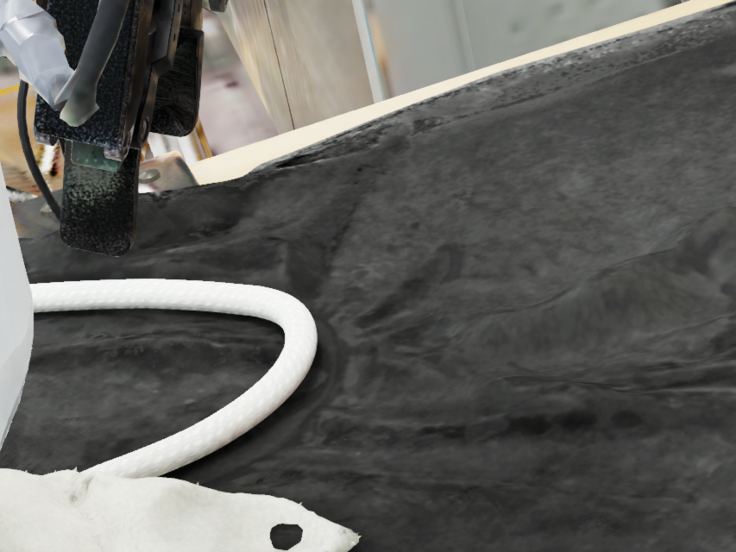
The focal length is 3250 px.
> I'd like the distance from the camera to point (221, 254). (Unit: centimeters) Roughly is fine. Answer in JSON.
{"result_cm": 130}
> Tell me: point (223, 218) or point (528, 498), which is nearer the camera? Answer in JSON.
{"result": "point (528, 498)"}
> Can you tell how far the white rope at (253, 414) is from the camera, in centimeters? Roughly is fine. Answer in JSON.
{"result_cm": 120}
